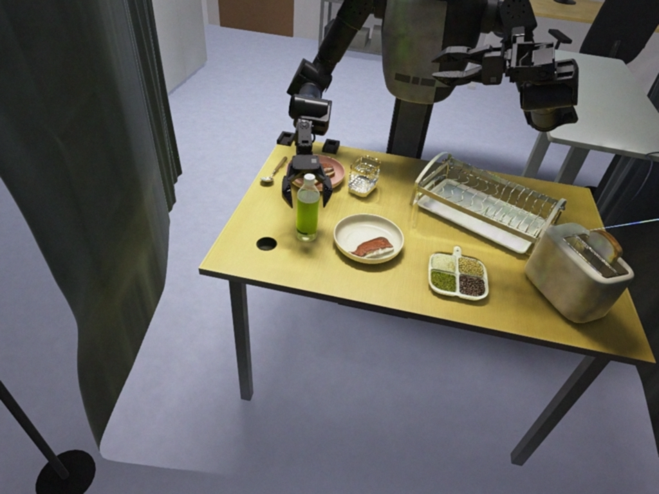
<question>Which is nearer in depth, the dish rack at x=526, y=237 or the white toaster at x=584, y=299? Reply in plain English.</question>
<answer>The white toaster is closest.</answer>
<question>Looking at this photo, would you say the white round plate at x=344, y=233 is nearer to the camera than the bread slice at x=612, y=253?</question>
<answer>Nope</answer>
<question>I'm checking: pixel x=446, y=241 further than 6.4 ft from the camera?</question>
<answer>Nope</answer>
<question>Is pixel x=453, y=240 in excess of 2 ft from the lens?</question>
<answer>Yep</answer>
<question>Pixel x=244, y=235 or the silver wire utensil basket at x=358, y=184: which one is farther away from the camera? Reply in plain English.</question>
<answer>The silver wire utensil basket at x=358, y=184, by depth.</answer>
